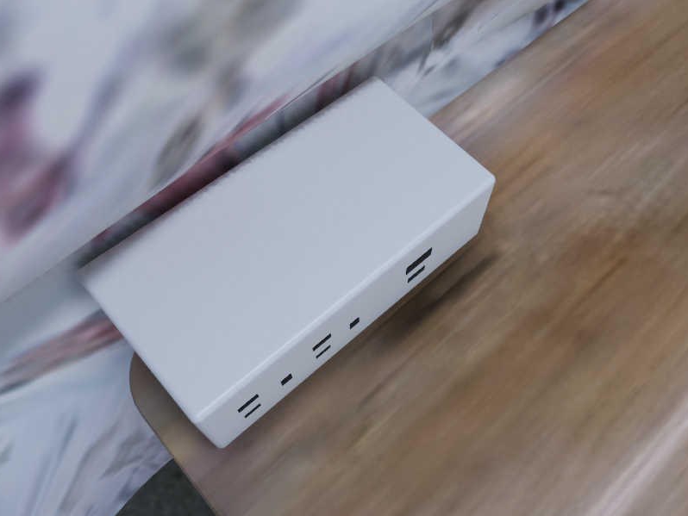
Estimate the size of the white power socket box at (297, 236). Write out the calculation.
Actual span ≈ 13.3 cm
Opposite edges: (145, 363), (433, 124)
Span in the image = sqrt((433 - 145)^2 + (363 - 124)^2) = 374 px
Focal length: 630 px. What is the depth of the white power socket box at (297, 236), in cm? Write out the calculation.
Depth = focal length * actual span / span in the image = 630 * 13.3 / 374 = 22.4 cm
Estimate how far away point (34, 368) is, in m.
0.237
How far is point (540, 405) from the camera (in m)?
0.238
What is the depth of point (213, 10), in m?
0.108
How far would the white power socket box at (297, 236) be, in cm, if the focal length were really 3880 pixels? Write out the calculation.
Depth = focal length * actual span / span in the image = 3880 * 13.3 / 374 = 138.0 cm
